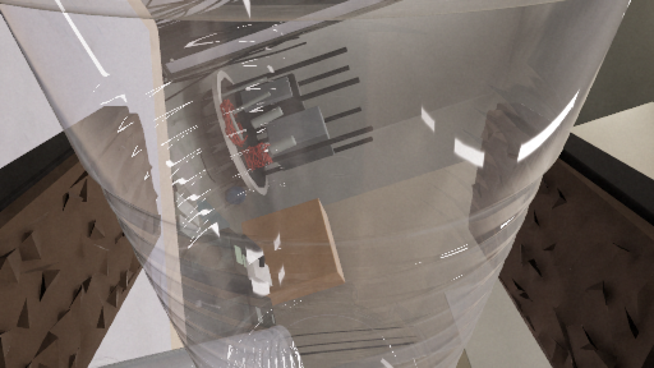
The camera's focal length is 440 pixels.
ok so the surface at column 32, row 155 and the surface at column 487, row 363, which one is further away from the camera in this shot
Tell me briefly.

The surface at column 487, row 363 is the more distant one.

Estimate the camera's range to the surface at column 53, row 346. Tell me briefly.

Looks like 4.8 centimeters.

Please estimate how far the surface at column 32, row 155 lies from the surface at column 487, row 363. Tell me briefly.

That's roughly 175.4 centimeters.

How far from the surface at column 538, row 357 is the surface at column 53, row 346? Tell me briefly.

Around 179.1 centimeters, point to point.

Is the surface at column 526, row 355 further away from the camera than the surface at column 13, row 83? Reply YES or NO.

YES

Measured from the camera, is the surface at column 538, row 357 farther than the surface at column 106, row 325? Reply YES or NO.

YES

How distant is the surface at column 526, row 355 from the surface at column 13, row 83? Tell me briefly.

Around 168.9 centimeters, point to point.

